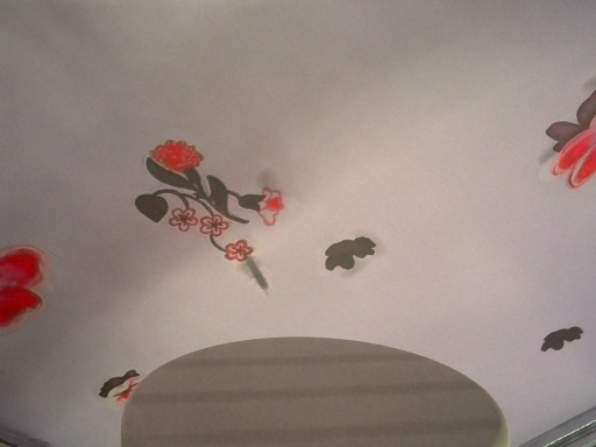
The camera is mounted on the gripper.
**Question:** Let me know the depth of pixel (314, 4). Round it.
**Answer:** 0.41 meters

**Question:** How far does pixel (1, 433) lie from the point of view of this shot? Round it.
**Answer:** 0.59 meters

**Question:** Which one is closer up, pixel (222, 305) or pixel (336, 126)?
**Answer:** Pixel (336, 126)

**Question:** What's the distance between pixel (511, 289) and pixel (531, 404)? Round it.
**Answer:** 0.20 meters

